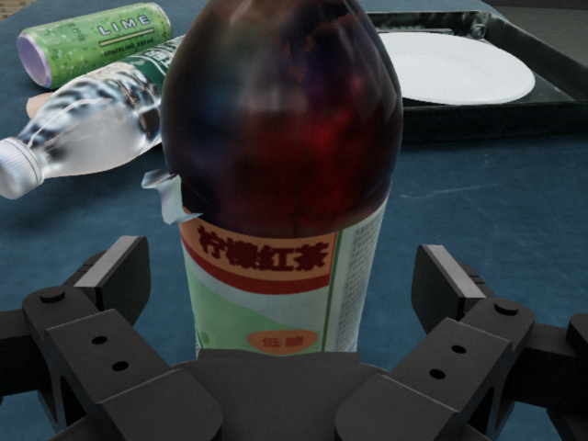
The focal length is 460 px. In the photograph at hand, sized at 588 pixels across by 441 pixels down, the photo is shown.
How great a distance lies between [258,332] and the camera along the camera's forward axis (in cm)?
13.9

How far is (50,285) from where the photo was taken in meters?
0.253

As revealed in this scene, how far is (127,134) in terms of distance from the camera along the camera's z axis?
306 mm

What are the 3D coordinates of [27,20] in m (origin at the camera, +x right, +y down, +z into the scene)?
(-0.353, -0.264, 0.606)

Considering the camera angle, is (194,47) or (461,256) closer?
(194,47)

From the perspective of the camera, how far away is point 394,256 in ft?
0.923

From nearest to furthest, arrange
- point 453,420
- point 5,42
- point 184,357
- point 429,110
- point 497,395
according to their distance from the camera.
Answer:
point 453,420 < point 497,395 < point 184,357 < point 429,110 < point 5,42

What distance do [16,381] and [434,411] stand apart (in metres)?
0.087

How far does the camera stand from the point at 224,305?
5.36 inches

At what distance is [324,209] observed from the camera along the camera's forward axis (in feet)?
0.358

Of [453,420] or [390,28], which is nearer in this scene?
[453,420]

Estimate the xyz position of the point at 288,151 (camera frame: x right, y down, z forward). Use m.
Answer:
(-0.001, -0.015, 0.099)

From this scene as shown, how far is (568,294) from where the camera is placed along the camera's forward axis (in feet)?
0.862

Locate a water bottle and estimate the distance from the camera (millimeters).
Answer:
(104, 133), 294 millimeters

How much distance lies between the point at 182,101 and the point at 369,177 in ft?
0.155

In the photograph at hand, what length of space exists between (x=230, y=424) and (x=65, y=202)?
284 mm

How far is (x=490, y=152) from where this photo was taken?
384 millimetres

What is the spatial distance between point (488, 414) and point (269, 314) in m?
0.065
